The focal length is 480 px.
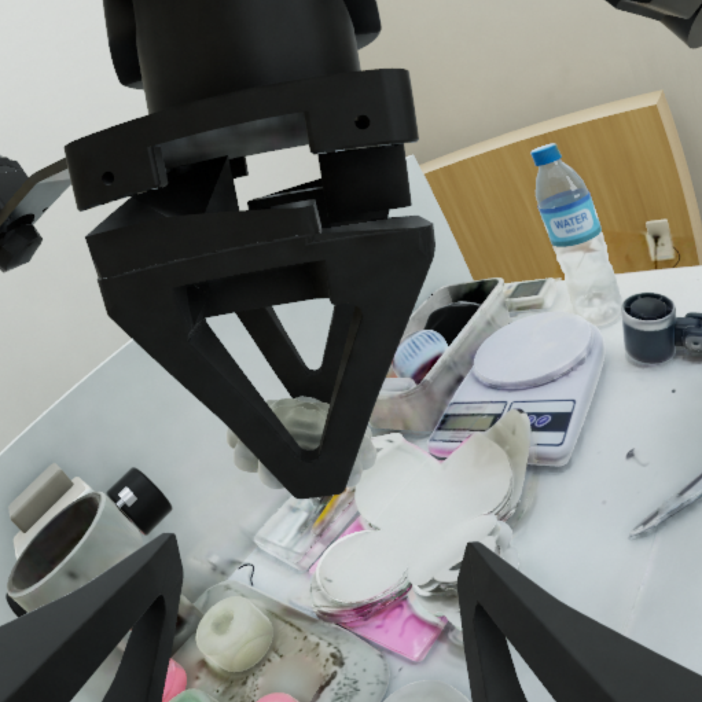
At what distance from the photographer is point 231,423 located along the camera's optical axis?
11.4 centimetres

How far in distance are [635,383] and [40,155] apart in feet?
4.46

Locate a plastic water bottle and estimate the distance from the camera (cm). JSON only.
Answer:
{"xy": [601, 301], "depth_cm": 50.1}

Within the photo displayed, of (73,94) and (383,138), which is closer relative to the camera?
(383,138)

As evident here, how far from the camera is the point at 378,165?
0.335ft

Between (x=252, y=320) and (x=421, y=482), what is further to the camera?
(x=421, y=482)

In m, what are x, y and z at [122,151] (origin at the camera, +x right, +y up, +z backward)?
(-0.039, 0.036, -0.073)

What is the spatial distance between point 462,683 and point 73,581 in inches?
9.51

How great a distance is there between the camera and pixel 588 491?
1.097 ft

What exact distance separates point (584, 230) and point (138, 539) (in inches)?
19.69

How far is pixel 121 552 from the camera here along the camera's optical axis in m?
0.23

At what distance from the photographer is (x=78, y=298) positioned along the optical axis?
1.09 meters

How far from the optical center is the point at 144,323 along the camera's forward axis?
0.09m

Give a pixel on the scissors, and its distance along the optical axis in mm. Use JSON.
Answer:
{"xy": [680, 497], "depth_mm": 273}

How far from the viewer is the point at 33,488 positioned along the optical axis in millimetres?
307

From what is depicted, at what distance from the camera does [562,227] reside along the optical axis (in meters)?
0.48

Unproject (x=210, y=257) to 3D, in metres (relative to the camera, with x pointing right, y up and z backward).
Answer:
(-0.025, 0.017, -0.085)

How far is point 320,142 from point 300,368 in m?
0.11
